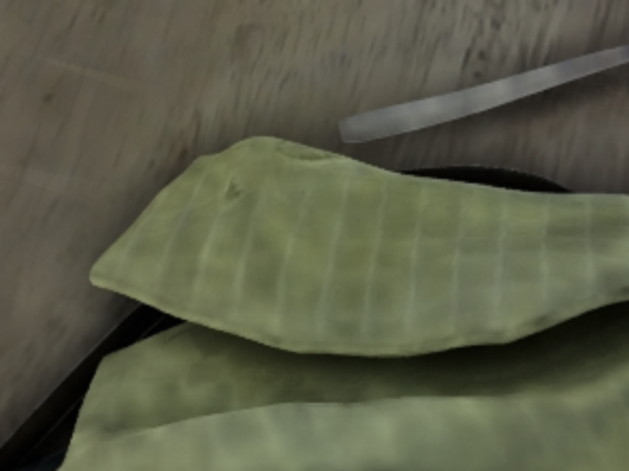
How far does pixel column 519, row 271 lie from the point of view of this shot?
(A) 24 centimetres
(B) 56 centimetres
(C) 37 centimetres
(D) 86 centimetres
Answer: C
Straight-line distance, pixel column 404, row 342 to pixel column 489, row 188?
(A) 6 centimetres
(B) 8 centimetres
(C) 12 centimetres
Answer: A
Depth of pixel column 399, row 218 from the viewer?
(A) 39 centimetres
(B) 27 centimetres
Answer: A
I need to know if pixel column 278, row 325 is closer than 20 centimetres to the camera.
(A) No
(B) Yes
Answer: A
